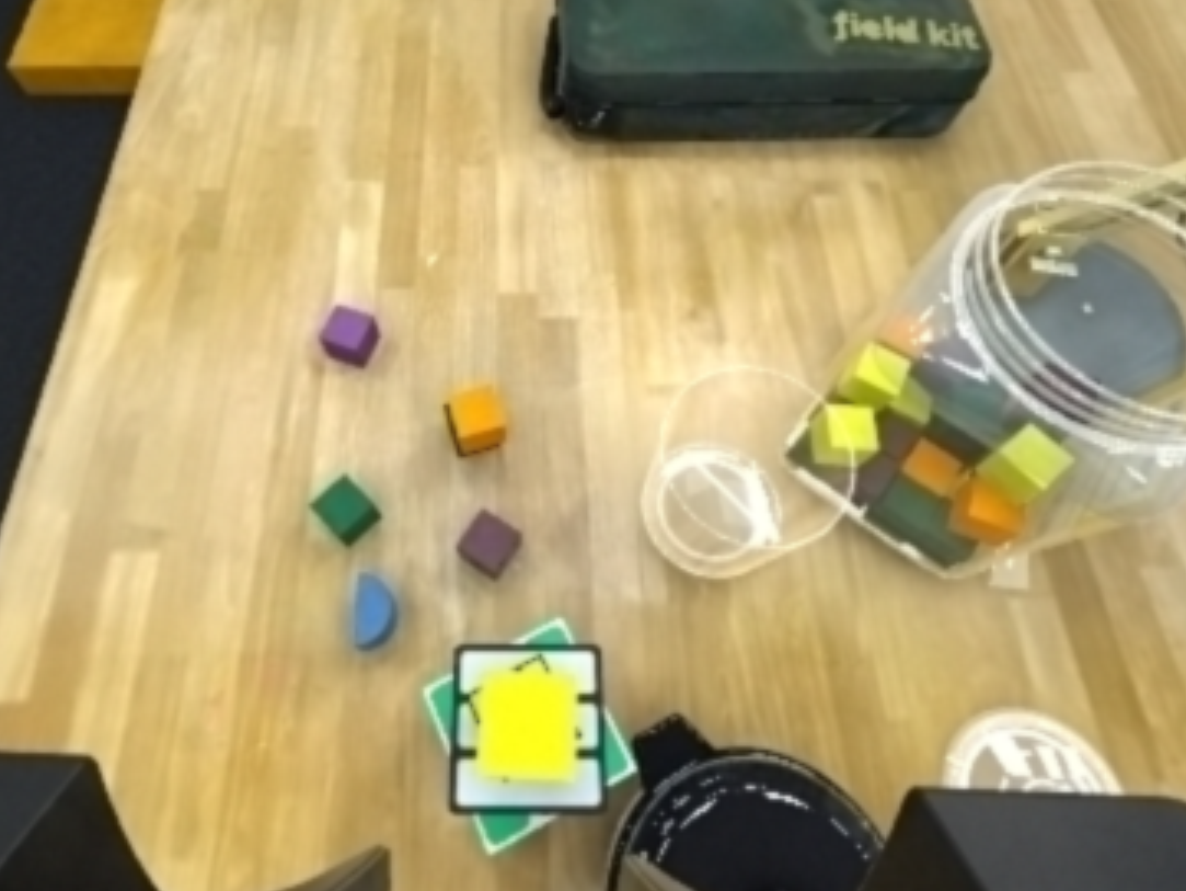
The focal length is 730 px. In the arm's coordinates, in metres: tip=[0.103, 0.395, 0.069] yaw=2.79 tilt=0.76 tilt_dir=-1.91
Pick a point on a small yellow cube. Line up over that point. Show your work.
Small yellow cube: pixel (543, 734)
Where the gripper would land: (511, 809)
Offset right in the picture ≈ 0.008 m
Offset up in the picture ≈ 0.023 m
Picture right, in the arm's axes = (cos(yaw), sin(yaw)) = (cos(2.79), sin(2.79)) = (-0.939, 0.344)
Picture up, in the arm's axes = (-sin(yaw), cos(yaw)) = (-0.344, -0.939)
Move = offset right · picture right + offset up · picture up = 0.008 · (-0.939, 0.344) + 0.023 · (-0.344, -0.939) = (-0.015, -0.019) m
Goal = tip + move = (0.103, 0.395) + (-0.015, -0.019) = (0.088, 0.376) m
Length of the move = √((-0.015)² + (-0.019)²) = 0.024 m
Already lined up (within 0.02 m)? 0.024 ≥ 0.02, so no
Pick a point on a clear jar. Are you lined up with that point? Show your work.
Clear jar: pixel (977, 363)
Where the gripper would land: (511, 809)
Offset right in the picture ≈ 0.173 m
Offset up in the picture ≈ 0.158 m
Picture right, in the arm's axes = (cos(yaw), sin(yaw)) = (cos(2.79), sin(2.79)) = (-0.939, 0.344)
Picture up, in the arm's axes = (-sin(yaw), cos(yaw)) = (-0.344, -0.939)
Move = offset right · picture right + offset up · picture up = 0.173 · (-0.939, 0.344) + 0.158 · (-0.344, -0.939) = (-0.217, -0.089) m
Goal = tip + move = (0.103, 0.395) + (-0.217, -0.089) = (-0.114, 0.306) m
Length of the move = √((-0.217)² + (-0.089)²) = 0.235 m
Lined up (within 0.02 m)? 0.235 ≥ 0.02, so no
